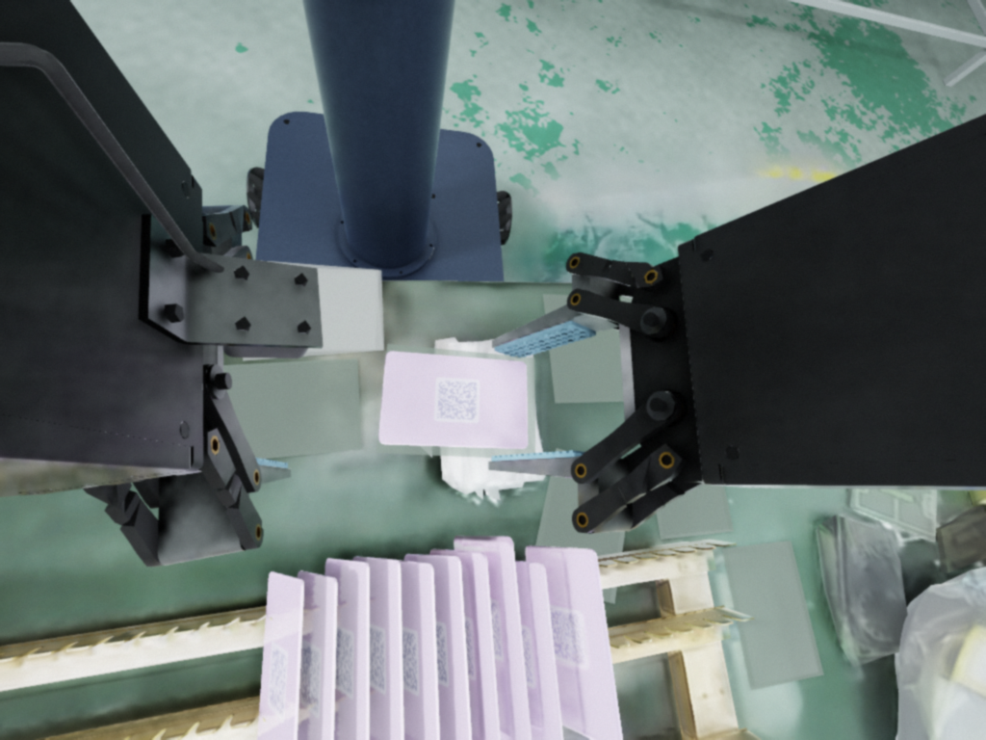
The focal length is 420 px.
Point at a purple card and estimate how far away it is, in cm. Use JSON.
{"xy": [439, 402], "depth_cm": 24.3}
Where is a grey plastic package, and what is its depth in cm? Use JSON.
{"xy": [856, 592], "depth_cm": 31.7}
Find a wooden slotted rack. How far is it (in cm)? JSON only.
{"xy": [703, 673], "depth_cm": 26.9}
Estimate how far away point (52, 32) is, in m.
0.08
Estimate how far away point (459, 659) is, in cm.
18.9
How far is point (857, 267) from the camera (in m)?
0.12
